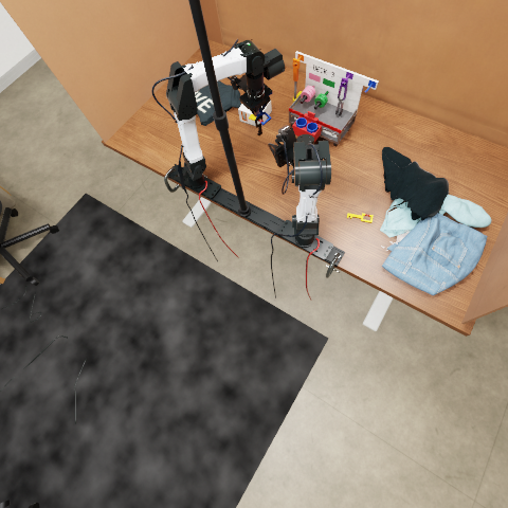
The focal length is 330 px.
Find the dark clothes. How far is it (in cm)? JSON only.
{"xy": [423, 193], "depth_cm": 115.0}
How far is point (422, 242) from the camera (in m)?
1.081
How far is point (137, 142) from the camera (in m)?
1.475
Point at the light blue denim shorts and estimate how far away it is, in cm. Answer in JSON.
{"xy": [452, 255], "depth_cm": 107.2}
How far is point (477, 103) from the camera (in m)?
1.219
